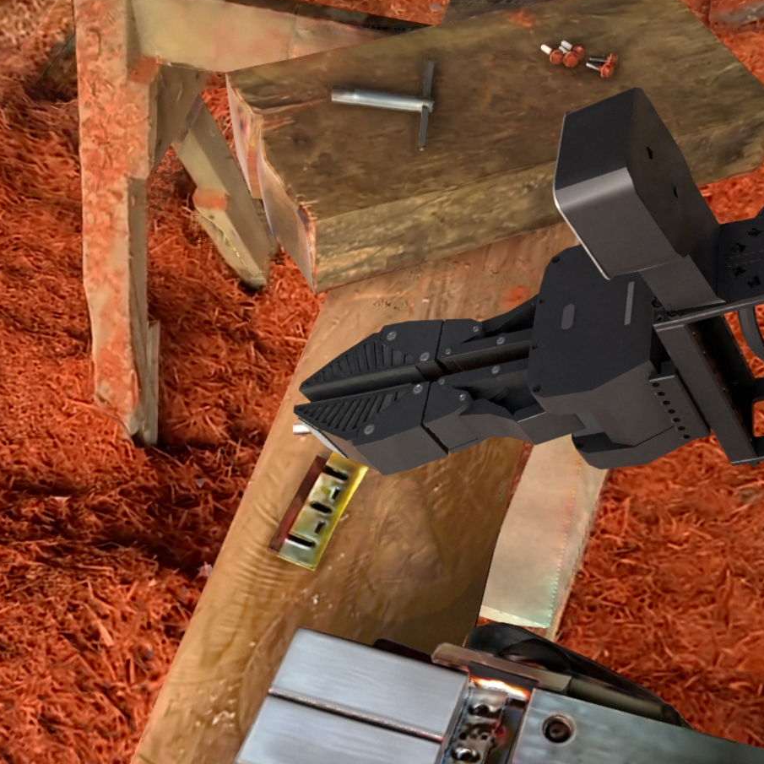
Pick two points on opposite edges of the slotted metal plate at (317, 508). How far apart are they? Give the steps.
Physical size ≈ 3.2 cm
Endpoints: (293, 496), (338, 519)
Apparent size = √((338 - 293)² + (519 - 496)²) = 51 px
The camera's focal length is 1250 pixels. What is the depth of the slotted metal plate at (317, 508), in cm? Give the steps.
Depth = focal length × physical size / apparent size = 1250 × 3.2 / 51 = 78.4 cm
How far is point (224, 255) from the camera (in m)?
1.729
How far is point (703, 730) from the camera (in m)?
1.444
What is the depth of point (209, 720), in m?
0.683
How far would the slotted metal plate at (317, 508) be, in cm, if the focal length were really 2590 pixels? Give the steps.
Depth = focal length × physical size / apparent size = 2590 × 3.2 / 51 = 162.5 cm
